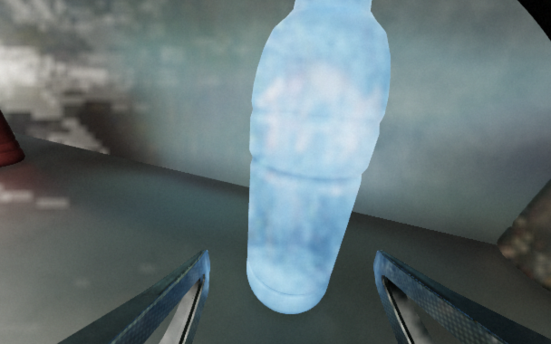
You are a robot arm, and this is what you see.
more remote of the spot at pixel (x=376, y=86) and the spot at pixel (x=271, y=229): The spot at pixel (x=271, y=229)
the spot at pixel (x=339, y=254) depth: 20.2cm
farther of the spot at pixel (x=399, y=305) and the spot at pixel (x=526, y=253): The spot at pixel (x=526, y=253)
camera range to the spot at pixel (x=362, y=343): 12.7cm
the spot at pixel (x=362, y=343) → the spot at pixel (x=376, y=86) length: 18.0cm
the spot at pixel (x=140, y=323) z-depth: 5.0cm
